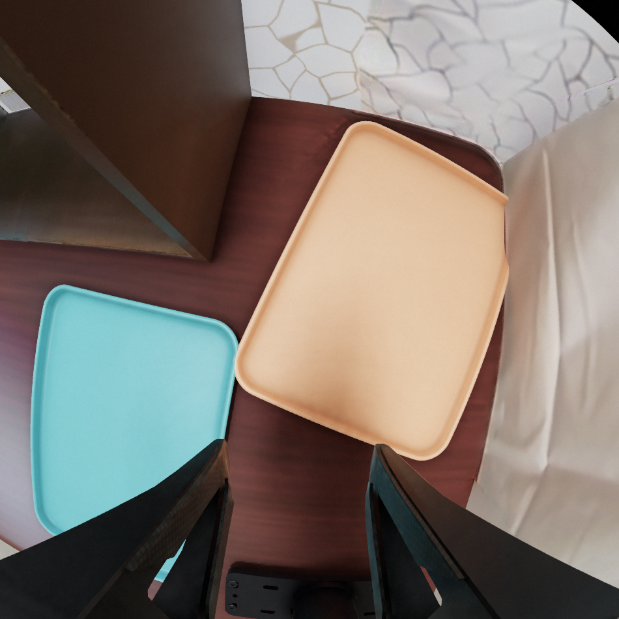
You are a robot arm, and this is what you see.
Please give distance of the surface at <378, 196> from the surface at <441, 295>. about 11 centimeters
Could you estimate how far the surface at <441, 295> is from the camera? about 30 centimeters
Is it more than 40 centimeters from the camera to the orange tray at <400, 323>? no
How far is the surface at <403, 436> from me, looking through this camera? about 28 centimeters
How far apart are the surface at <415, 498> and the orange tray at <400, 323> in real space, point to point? about 24 centimeters
